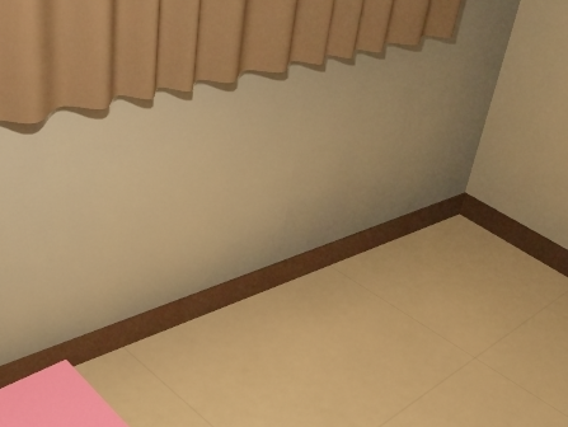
Along the camera's viewing axis, point [243, 9] is 1.90 m out.
Measured point to point, point [135, 201] and point [64, 299] are 0.31 m apart.
Between point [228, 167] and point [243, 9], the distance is 0.48 m.
The z-distance from the camera to point [376, 12] is 2.24 m.
The camera sees point [135, 268] at a depth of 2.17 m.
As the crow flies, point [243, 56] to point [376, 12] is 0.44 m.
From the lens, point [228, 167] is about 2.23 m away.
Along the camera's viewing axis, point [243, 56] is 2.03 m out.
